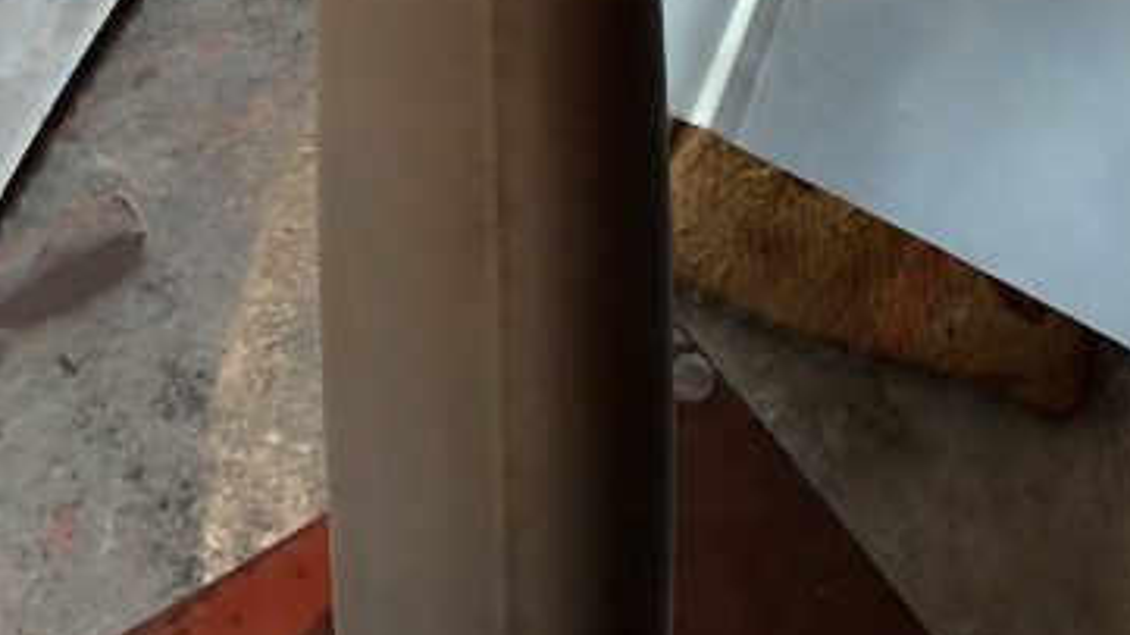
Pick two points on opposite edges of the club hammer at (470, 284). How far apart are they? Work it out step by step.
True span ~ 3.3 cm
Edges: (319, 288), (672, 280)
Apparent span = sqrt((672 - 319)**2 + (288 - 280)**2) = 353 px
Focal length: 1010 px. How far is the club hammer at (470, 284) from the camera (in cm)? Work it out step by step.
Depth = focal length * true span / apparent span = 1010 * 3.3 / 353 = 9.4 cm
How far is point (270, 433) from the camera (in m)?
0.490
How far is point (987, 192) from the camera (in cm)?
18.9
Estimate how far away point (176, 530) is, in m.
0.468
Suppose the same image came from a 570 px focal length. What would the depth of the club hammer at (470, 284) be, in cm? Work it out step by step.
Depth = focal length * true span / apparent span = 570 * 3.3 / 353 = 5.3 cm
